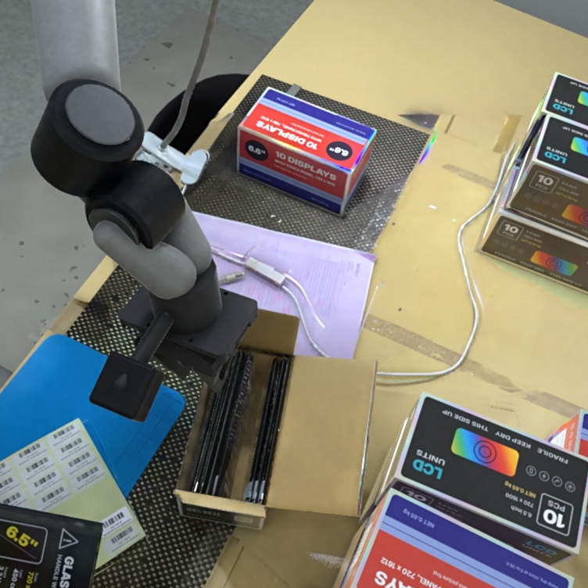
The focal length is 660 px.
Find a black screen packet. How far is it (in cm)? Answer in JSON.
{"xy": [220, 415], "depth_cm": 71.5}
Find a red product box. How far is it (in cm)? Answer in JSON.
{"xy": [278, 123], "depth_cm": 95.9}
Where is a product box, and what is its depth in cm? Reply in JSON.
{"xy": [559, 254], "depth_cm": 93.6}
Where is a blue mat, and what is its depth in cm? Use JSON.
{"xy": [49, 389], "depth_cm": 80.7}
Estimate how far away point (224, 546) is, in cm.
73.5
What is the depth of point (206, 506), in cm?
61.7
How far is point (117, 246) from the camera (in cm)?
46.7
